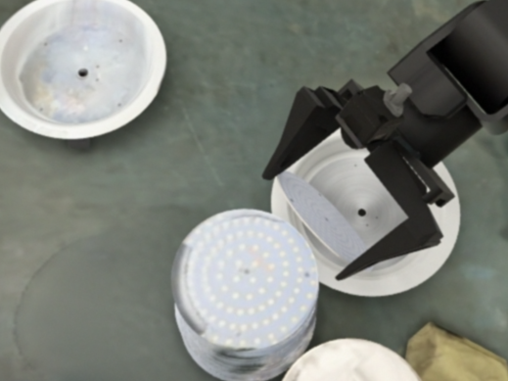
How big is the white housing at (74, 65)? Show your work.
Real size: about 16.5 cm
Opposite edges: (17, 123), (135, 5)
Size in pixels = sqrt((135 - 17)^2 + (123 - 5)^2) = 167 px
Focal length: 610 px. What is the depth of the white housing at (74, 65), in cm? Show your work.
Distance = focal length * real size / size in pixels = 610 * 16.5 / 167 = 60.3 cm
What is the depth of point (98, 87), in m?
0.59
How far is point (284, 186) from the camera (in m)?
0.47
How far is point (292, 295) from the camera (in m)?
0.45
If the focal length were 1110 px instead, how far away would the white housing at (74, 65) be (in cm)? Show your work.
Distance = focal length * real size / size in pixels = 1110 * 16.5 / 167 = 109.7 cm
